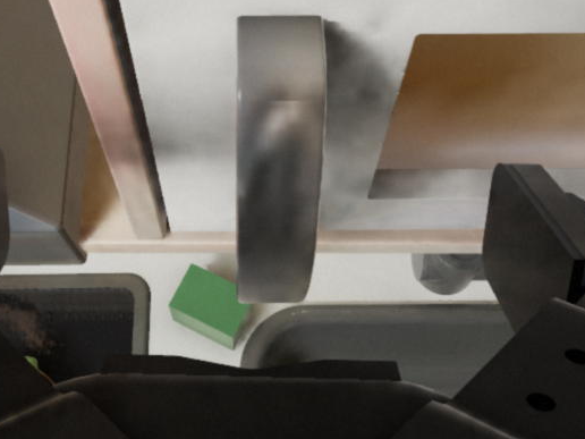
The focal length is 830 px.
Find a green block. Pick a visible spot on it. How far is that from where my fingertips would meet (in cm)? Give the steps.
Where the fingertips would meet: pixel (248, 191), depth: about 15.3 cm
Green block: pixel (206, 307), depth: about 44.5 cm
Ahead = object depth - fingertip depth = 44.5 - 15.3 = 29.2 cm
Right of the fingertips: about -2.5 cm
Down from the fingertips: about 8.7 cm
Total distance = sqrt(ahead^2 + right^2 + down^2) = sqrt(29.2^2 + (-2.5)^2 + 8.7^2) = 30.6 cm
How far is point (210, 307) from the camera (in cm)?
44.5
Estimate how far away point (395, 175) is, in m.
0.21
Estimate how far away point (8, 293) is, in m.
0.48
